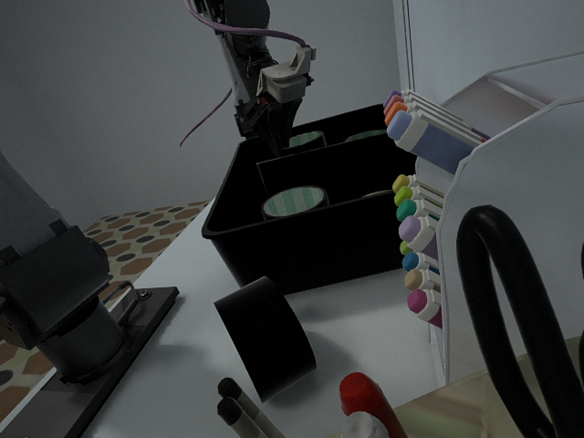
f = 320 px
How far does the camera sit from pixel (355, 395) (inches)? Digits only.
4.8

Distance of the periwinkle blue highlighter @ (439, 150) from the lens (inches)? Digits only.
4.9

Is it the black capped pen @ (242, 422) or the black-handled scissors @ (536, 318) that's closer to the camera?
black-handled scissors

Does the camera see the black tape roll @ (277, 332) from a shorter distance than pixel (582, 361)?
no

